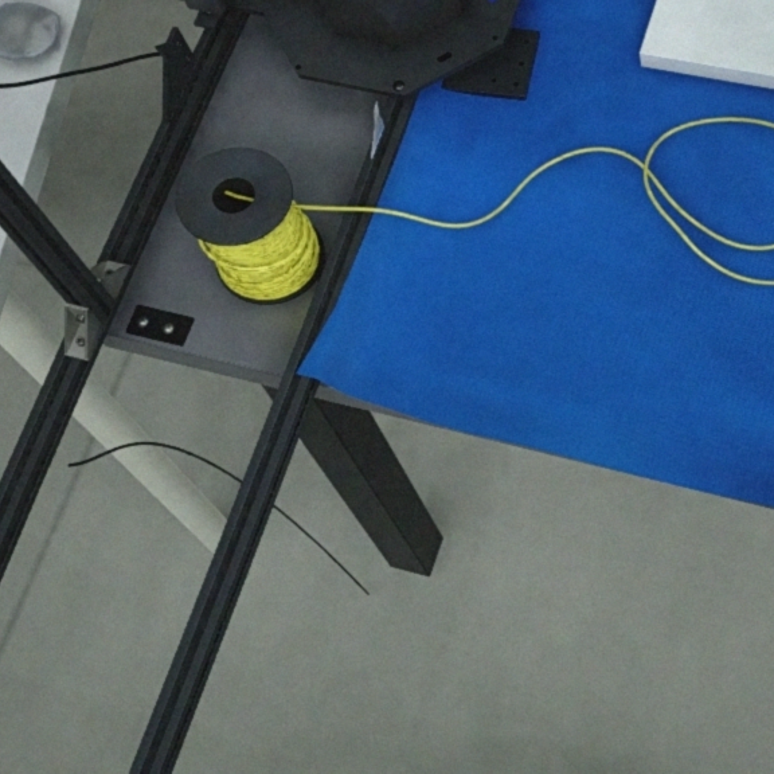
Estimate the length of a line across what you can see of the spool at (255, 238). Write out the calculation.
Actual size ≈ 11.8 cm
Edges: (211, 153), (288, 300)
Size in the image = √((288 - 211)² + (300 - 153)²) = 166 px
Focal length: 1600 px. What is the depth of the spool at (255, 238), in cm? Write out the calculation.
Distance from the camera = focal length · actual size / size in the image = 1600 · 11.8 / 166 = 113.7 cm
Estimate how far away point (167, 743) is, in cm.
100.2
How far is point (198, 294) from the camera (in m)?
1.16
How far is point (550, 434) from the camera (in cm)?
107.2
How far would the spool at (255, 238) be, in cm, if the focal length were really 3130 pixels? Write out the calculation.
Distance from the camera = focal length · actual size / size in the image = 3130 · 11.8 / 166 = 222.5 cm
